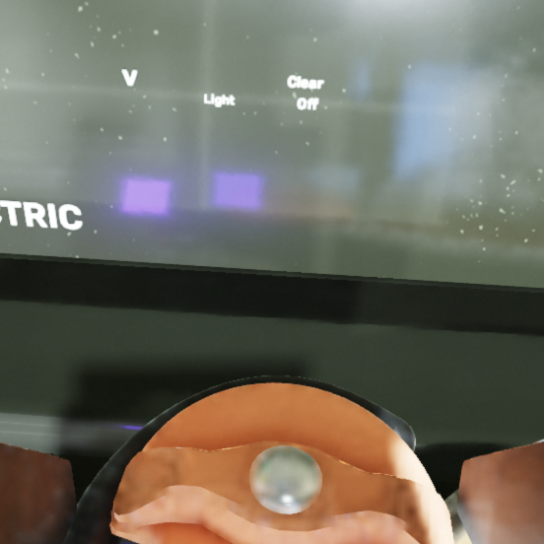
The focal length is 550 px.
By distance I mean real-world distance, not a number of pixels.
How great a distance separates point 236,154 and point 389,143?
43mm

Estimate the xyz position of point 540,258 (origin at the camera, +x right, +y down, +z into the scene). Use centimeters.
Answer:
(8.2, -0.4, 16.9)

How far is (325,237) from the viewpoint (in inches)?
6.59

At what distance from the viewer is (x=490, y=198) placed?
161mm

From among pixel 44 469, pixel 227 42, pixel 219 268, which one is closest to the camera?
pixel 44 469

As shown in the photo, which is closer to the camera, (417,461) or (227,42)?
(417,461)

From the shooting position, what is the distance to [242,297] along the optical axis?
226 mm

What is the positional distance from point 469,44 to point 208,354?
0.161 m

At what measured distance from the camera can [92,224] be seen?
0.167 metres

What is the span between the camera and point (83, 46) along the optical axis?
5.78 inches

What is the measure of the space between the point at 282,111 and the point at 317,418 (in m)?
0.084

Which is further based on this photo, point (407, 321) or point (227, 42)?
point (407, 321)

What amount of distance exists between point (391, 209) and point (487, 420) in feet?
0.501

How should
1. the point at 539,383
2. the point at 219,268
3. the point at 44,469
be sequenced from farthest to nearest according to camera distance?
the point at 539,383 > the point at 219,268 > the point at 44,469

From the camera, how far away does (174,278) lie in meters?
0.222

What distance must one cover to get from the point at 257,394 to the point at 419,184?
8.0 centimetres

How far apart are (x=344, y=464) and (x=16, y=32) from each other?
0.137 m

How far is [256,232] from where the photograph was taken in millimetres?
167

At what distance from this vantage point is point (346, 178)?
0.159 m

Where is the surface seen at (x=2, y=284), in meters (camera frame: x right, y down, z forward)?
(-0.114, 0.005, 0.227)

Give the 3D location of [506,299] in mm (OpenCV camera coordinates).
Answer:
(94, 11, 222)

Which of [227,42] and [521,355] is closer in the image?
[227,42]

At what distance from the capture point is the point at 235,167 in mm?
159
